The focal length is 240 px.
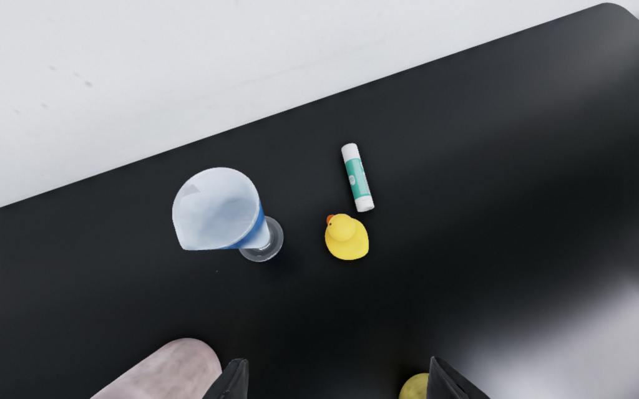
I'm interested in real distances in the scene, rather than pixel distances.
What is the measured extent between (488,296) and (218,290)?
0.283m

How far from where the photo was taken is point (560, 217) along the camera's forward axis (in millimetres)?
275

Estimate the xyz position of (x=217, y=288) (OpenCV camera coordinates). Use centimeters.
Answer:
(-10.6, 9.3, 24.4)

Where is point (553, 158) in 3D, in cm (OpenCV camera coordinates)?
(29.8, -5.2, 30.0)

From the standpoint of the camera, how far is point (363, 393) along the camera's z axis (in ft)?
0.716

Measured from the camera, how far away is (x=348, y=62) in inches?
11.40

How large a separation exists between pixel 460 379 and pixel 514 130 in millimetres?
349

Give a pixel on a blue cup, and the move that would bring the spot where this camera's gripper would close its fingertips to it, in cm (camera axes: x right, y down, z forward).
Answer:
(241, 224), offset (-8.5, -4.7, 13.6)

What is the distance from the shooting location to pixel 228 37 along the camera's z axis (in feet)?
0.678

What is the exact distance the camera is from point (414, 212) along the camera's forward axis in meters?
0.274

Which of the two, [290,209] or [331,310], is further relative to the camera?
[290,209]

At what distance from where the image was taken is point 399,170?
0.291 metres

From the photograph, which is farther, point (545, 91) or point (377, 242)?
point (545, 91)

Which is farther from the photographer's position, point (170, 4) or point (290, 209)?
point (290, 209)

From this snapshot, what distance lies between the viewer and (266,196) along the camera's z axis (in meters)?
0.277

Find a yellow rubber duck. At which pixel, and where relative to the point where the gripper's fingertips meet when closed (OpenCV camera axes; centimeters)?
(339,229), offset (1.0, -4.3, 13.1)

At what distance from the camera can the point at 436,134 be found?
0.308 metres

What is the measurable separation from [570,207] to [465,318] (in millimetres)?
192

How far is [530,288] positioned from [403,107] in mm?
256
